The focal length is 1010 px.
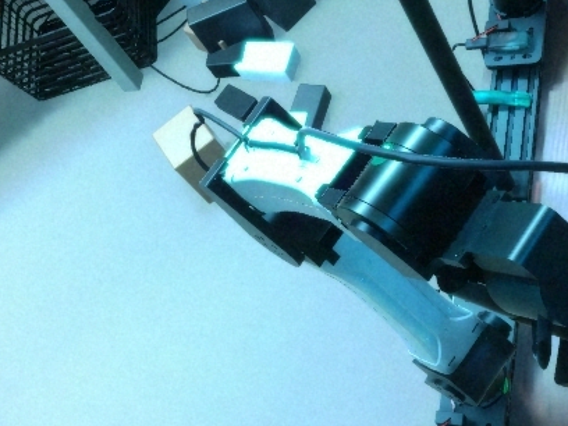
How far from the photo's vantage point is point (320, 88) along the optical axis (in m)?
2.281

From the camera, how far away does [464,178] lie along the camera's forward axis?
60.7 centimetres

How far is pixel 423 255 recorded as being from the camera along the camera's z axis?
62.0 centimetres

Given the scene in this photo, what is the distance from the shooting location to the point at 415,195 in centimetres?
59.2

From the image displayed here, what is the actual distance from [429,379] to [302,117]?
129.8 cm

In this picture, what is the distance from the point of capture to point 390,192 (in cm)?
59.2

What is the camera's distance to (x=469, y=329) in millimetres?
953

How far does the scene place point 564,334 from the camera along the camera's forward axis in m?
0.645

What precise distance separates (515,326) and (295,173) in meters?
0.514

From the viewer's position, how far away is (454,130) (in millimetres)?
613

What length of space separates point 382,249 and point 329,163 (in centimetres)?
7.7

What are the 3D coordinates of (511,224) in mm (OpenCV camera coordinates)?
(125, 7, 557)

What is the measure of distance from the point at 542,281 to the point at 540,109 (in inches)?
30.16

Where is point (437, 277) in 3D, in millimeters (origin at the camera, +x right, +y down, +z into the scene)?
(98, 42, 649)

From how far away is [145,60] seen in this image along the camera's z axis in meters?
2.526

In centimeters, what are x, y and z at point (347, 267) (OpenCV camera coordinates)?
(5.4, 4.7, 86.9)
